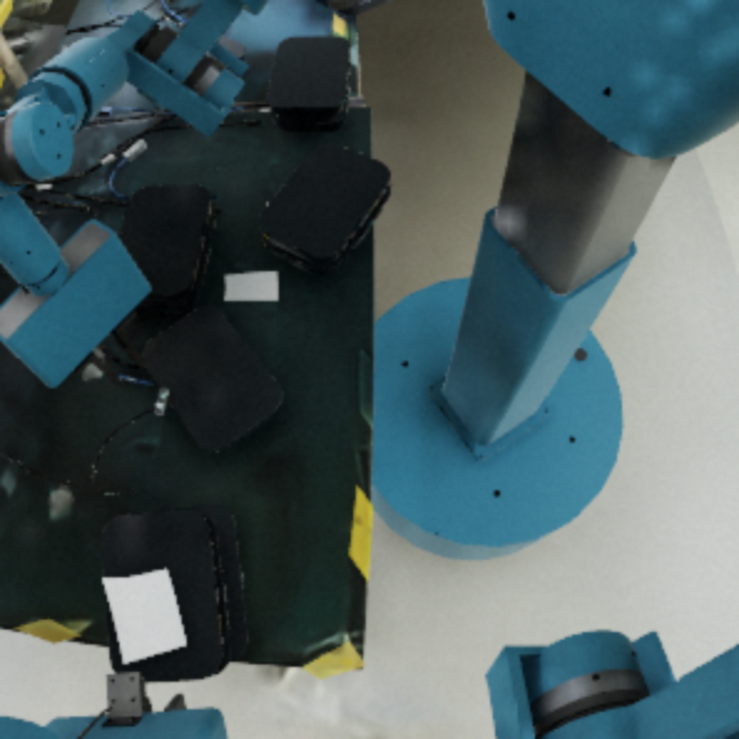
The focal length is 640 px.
Relative to the camera, is the point at (578, 1) farther off than the white paper slip at (145, 605)? Write 1 for yes and 0 for no.
0
Hey, which is nearer the camera, the point at (660, 488) or the black box at (322, 195)?
the black box at (322, 195)
Which is closer: the point at (561, 135), the point at (705, 287)?
the point at (561, 135)
I'm trying to tell which is farther from the camera, the point at (1, 180) or the point at (359, 314).
the point at (359, 314)
